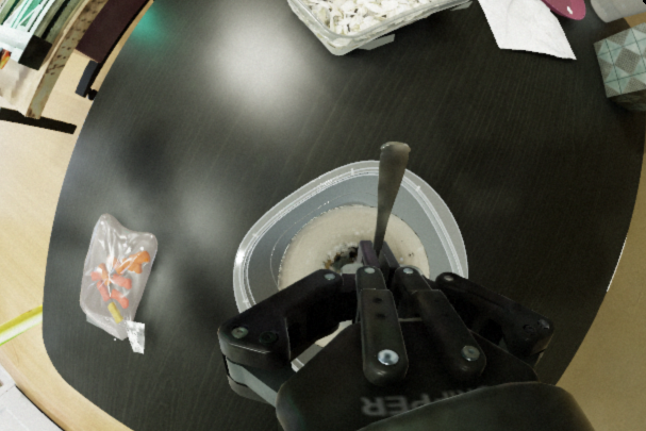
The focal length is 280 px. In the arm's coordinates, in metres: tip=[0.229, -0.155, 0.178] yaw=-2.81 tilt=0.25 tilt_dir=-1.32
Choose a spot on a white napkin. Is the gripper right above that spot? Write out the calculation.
White napkin: pixel (510, 21)
Spot straight below the gripper: (349, 236)
Offset right in the image ≈ 0.218 m
Offset up in the image ≈ 0.301 m
Image right, in the arm's axes = (cos(yaw), sin(yaw)) = (cos(-2.81), sin(-2.81)) = (-0.946, -0.326)
Image up, in the arm's axes = (-sin(yaw), cos(yaw)) = (0.326, -0.946)
Move = offset right × image right + offset up × image up = 0.218 × (-0.946, -0.326) + 0.301 × (0.326, -0.946) = (-0.108, -0.356) m
Target = tip + move = (0.229, -0.155) + (-0.108, -0.356) = (0.121, -0.511) m
Distance to move = √((-0.108)² + (-0.356)²) = 0.372 m
Lined up (within 0.02 m)? 0.372 ≥ 0.02, so no
